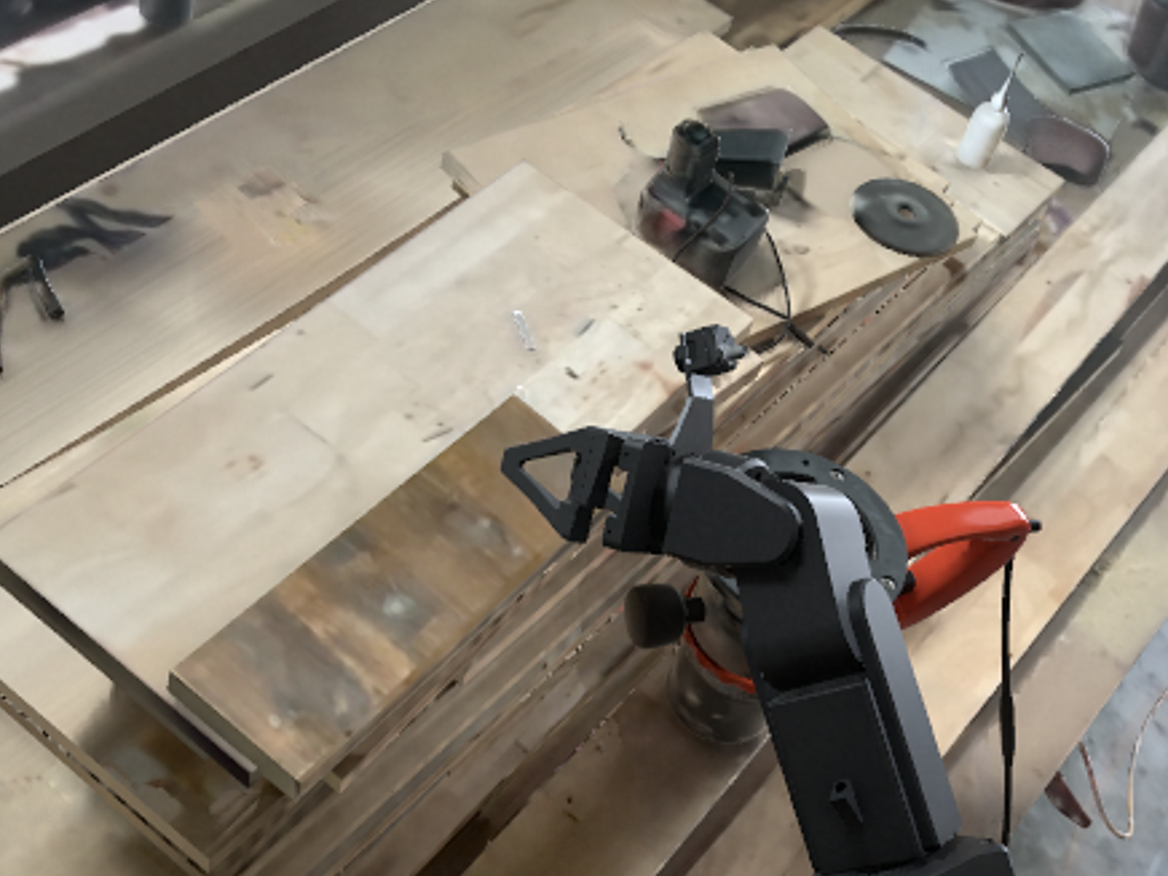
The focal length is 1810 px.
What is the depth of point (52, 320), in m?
1.596
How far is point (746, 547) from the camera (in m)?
1.000
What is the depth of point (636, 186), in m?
1.588
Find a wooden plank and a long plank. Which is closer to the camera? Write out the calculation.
Wooden plank: pixel (459, 523), depth ≈ 115.3 cm
Long plank: pixel (620, 807), depth ≈ 142.0 cm
Comparison: 115.3 < 142.0
Closer: wooden plank
